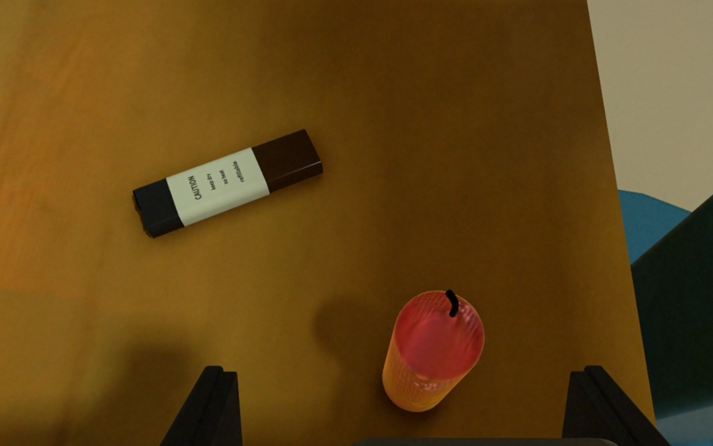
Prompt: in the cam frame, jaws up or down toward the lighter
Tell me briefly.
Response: The gripper should go up.

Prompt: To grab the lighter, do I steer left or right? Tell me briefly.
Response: Left.

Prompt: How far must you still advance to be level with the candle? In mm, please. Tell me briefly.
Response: About 29 millimetres.

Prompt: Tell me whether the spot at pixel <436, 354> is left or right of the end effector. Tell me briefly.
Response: That's right.

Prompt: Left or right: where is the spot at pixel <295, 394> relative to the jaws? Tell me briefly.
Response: Left for the spot at pixel <295, 394>.

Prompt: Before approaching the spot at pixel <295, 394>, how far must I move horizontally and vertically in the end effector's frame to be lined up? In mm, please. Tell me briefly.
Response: It's 34 millimetres to the left and 55 millimetres down.

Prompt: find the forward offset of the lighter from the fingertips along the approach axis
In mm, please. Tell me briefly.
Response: The lighter is 144 millimetres ahead.

